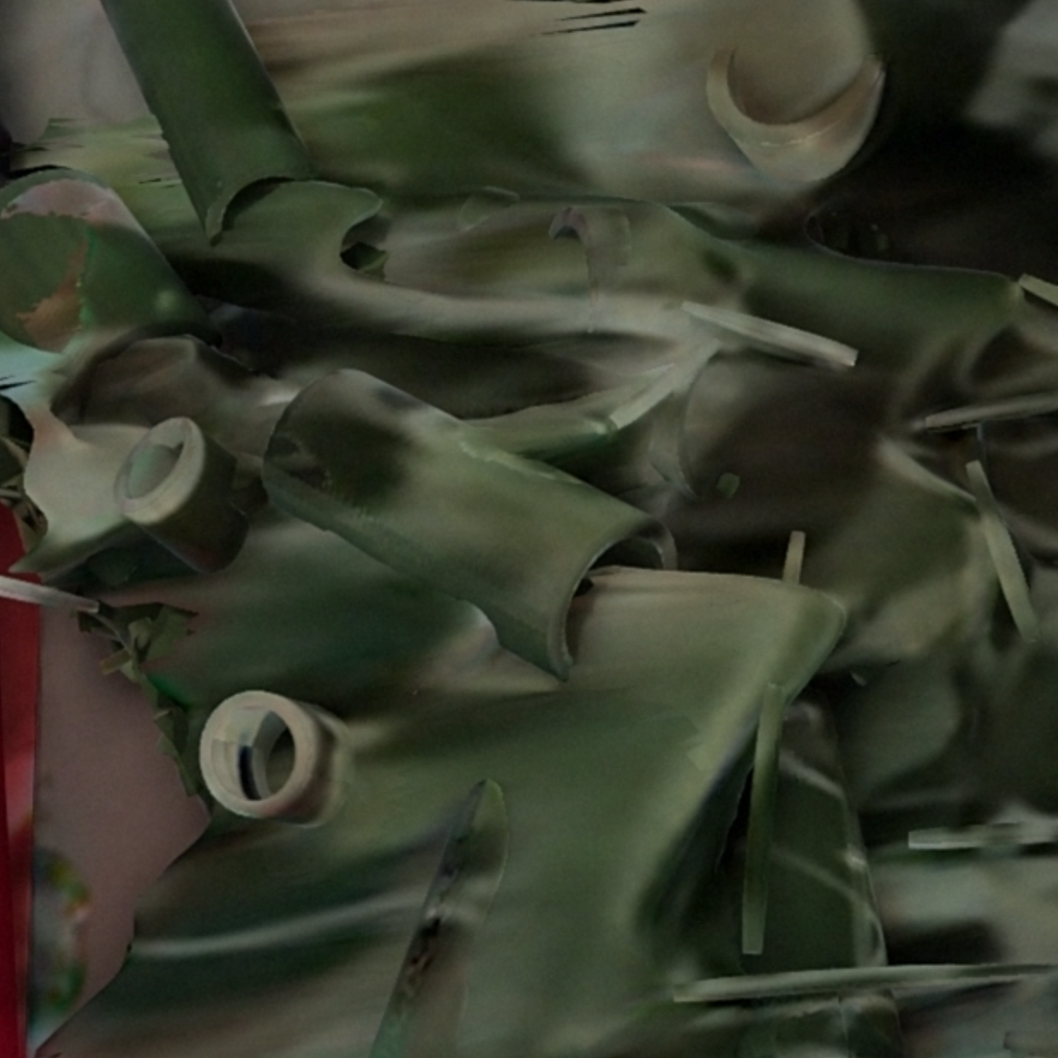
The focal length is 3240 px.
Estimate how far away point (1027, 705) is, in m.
0.491
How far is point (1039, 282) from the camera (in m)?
0.499
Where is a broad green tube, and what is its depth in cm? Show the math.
Pixel: (374, 446)
Endpoints: (424, 586), (502, 450)
Span in pixels = √((502 − 424)² + (586 − 450)²) = 157 px
Physical span ≈ 2.5 cm
Depth = focal length × physical span ÷ span in pixels = 3240 × 2.5 ÷ 157 = 51.6 cm
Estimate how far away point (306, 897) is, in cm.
54.5
